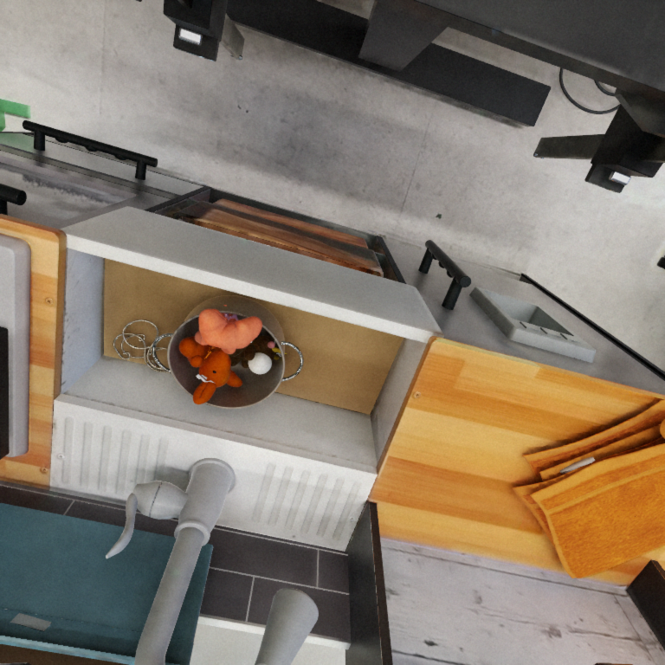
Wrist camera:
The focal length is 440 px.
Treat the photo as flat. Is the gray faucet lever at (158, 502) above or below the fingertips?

Above.

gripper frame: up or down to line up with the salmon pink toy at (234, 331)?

Down.

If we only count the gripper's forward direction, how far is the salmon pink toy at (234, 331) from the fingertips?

0.314 m.

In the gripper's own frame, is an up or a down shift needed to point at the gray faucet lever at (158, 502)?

Down.

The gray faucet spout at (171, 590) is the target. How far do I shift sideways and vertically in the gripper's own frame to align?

Left by 0.118 m / down by 0.209 m.

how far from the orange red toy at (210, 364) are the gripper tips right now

0.390 m.

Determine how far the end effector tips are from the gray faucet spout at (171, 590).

0.308 m.

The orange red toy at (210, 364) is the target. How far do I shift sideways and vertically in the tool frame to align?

Left by 0.121 m / down by 0.093 m.

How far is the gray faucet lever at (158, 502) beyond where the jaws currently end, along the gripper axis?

0.268 m.

